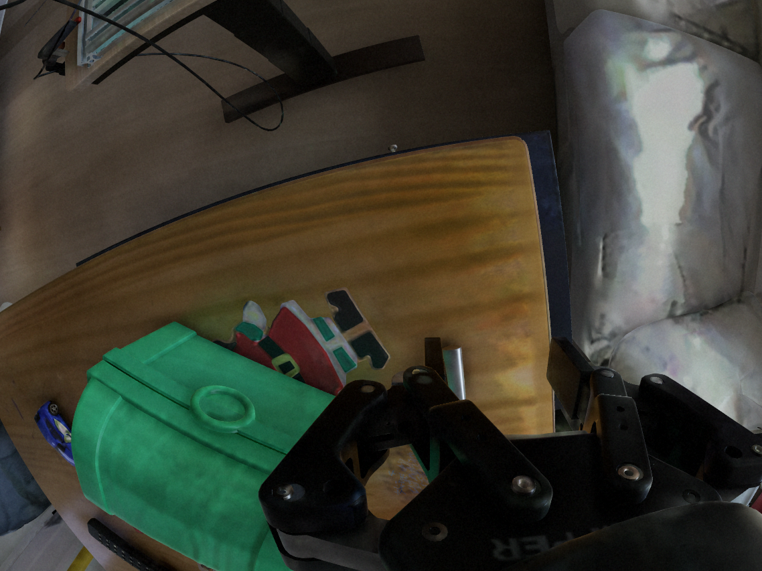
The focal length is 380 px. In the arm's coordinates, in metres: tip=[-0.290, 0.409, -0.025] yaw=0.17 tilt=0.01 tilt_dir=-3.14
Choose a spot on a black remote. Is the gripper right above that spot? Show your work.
Black remote: at (160, 569)
Going straight down, the gripper lands at: (487, 336)
Offset right in the image ≈ -0.325 m
Offset up in the image ≈ -0.283 m
Image right, in the arm's axes = (cos(yaw), sin(yaw)) = (cos(0.17), sin(0.17)) = (0.986, 0.169)
Image up, in the arm's axes = (-sin(yaw), cos(yaw)) = (-0.169, 0.986)
Move = offset right × image right + offset up × image up = -0.325 × (0.986, 0.169) + (-0.283) × (-0.169, 0.986) = (-0.273, -0.334) m
Goal = tip + move = (-0.290, 0.409) + (-0.273, -0.334) = (-0.563, 0.075) m
Distance to move = √((-0.273)² + (-0.334)²) = 0.431 m
Lined up (within 0.02 m)? 0.431 ≥ 0.02, so no
